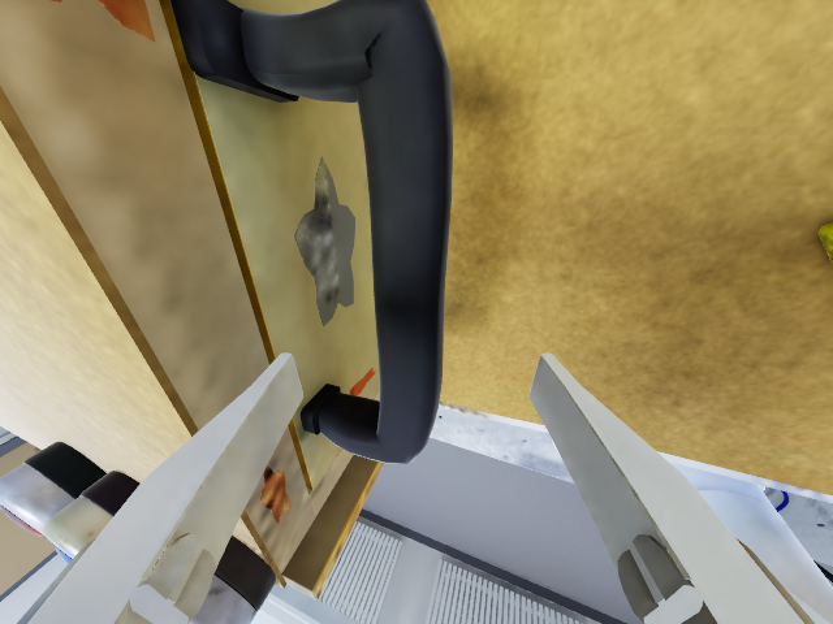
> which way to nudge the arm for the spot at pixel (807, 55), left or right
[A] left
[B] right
B
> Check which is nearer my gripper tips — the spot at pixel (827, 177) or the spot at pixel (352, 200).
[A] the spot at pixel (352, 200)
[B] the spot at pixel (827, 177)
A
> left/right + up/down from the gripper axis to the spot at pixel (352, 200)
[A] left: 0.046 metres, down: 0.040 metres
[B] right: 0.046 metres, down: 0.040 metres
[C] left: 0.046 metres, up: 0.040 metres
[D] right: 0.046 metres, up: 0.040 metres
C
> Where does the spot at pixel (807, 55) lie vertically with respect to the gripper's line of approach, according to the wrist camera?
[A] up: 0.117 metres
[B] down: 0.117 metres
A
